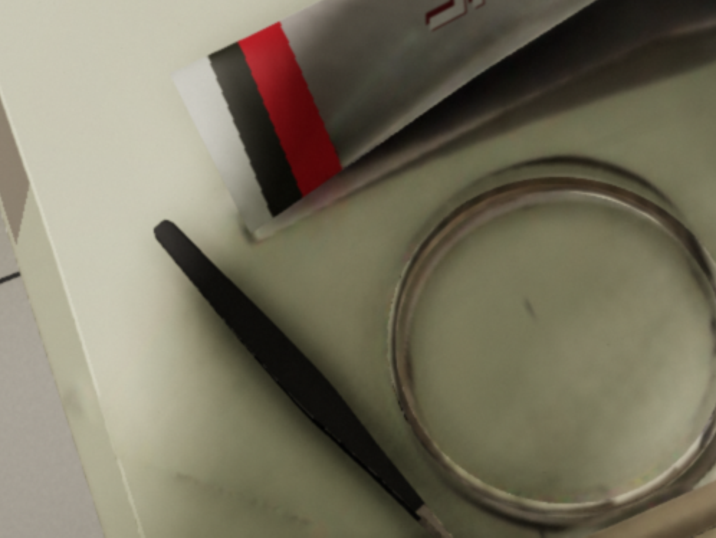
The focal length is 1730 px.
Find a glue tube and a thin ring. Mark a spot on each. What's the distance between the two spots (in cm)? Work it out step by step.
Glue tube: pixel (276, 110), depth: about 45.0 cm
Thin ring: pixel (437, 235), depth: about 43.3 cm
Difference across the image: about 5.1 cm
Depth difference = 45.0 - 43.3 = 1.7 cm
Distance = sqrt(difference across the image^2 + depth difference^2) = sqrt(5.1^2 + 1.7^2) = 5.4 cm
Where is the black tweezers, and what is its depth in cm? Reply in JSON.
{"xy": [305, 389], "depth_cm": 41.6}
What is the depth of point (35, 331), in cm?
123.6
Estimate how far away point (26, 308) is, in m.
1.244
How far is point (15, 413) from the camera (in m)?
1.211
